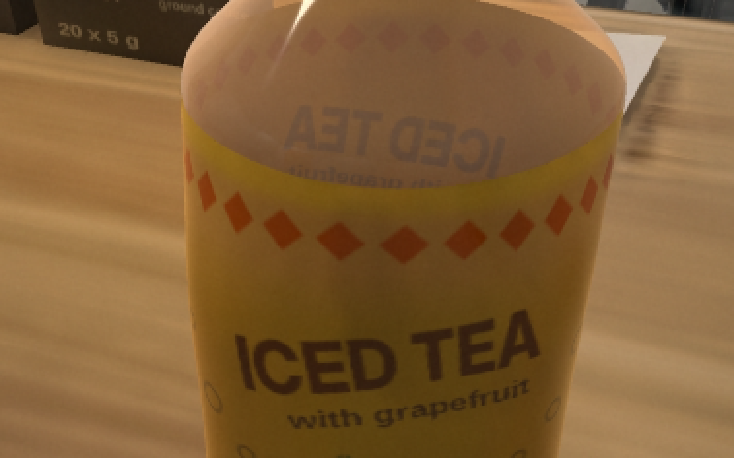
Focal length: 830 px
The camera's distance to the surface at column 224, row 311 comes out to 11.8 cm.
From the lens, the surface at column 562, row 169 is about 10.7 cm away.
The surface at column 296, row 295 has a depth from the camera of 11.1 cm.
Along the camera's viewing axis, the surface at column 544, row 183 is 10.6 cm out.
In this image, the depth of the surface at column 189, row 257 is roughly 12.4 cm.
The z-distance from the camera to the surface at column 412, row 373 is 11.9 cm.
